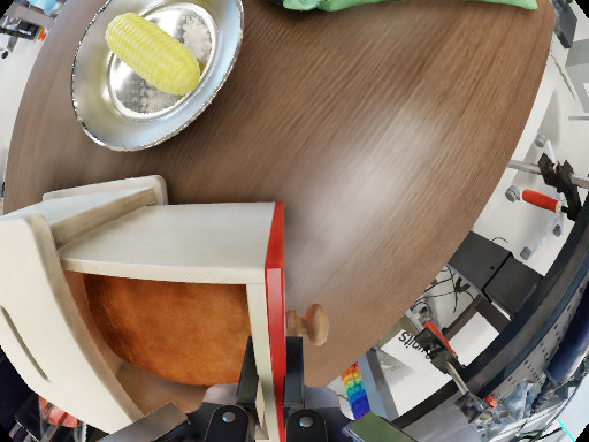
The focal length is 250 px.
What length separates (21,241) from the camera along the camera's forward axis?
0.05 metres

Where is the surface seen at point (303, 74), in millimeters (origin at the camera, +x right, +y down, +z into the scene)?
(5, -92, 135)

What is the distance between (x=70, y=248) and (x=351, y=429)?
120 millimetres

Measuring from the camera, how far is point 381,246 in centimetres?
16.6

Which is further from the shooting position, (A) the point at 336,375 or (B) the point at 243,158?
(A) the point at 336,375

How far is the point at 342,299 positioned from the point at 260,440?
11.6 cm

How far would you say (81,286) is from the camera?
0.342 feet

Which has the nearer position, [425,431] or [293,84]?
[293,84]

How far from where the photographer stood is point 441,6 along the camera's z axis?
0.375ft

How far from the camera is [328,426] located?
2.27 inches

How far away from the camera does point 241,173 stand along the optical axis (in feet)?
0.50

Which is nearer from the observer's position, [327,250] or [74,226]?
[74,226]

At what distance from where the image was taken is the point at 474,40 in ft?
0.40

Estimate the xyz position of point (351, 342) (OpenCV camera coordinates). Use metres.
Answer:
(0.049, 0.105, 0.191)

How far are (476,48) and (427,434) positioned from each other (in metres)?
0.41

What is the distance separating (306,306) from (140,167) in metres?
0.16

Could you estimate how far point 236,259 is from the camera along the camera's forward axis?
7.0 cm
